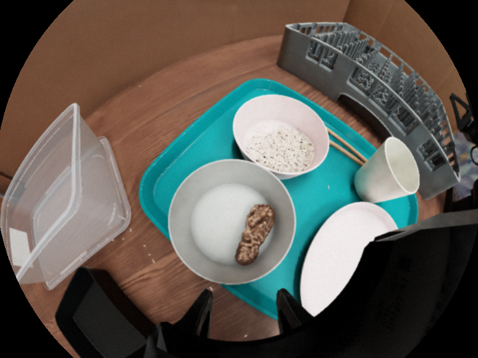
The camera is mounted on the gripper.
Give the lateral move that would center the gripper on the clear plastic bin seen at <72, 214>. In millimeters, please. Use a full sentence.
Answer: Measured sideways from the fingers, the position of the clear plastic bin seen at <72, 214> is 150 millimeters left.
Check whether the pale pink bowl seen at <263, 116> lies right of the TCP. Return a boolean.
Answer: True
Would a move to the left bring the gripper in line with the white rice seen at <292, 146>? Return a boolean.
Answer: False
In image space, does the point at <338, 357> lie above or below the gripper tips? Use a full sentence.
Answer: In the image, the point at <338, 357> is below the gripper tips.
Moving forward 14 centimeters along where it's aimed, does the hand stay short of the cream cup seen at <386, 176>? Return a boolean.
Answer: False
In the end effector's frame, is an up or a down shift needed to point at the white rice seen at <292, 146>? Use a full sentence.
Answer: For pointing at the white rice seen at <292, 146>, the required vertical shift in the gripper's frame is up.
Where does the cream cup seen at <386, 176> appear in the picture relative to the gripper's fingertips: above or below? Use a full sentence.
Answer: In the picture, the cream cup seen at <386, 176> is above the gripper's fingertips.
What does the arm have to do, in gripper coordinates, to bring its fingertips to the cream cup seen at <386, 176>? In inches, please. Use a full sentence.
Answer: The hand-frame displacement from the fingertips to the cream cup seen at <386, 176> is 6.4 inches right, 2.6 inches up and 2.5 inches forward.
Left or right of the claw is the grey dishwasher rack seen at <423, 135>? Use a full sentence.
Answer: From the hand's current position, the grey dishwasher rack seen at <423, 135> is to the right.
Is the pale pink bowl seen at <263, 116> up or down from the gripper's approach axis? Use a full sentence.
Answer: To aim directly at the pale pink bowl seen at <263, 116>, the end effector must shift, in its own frame, up.
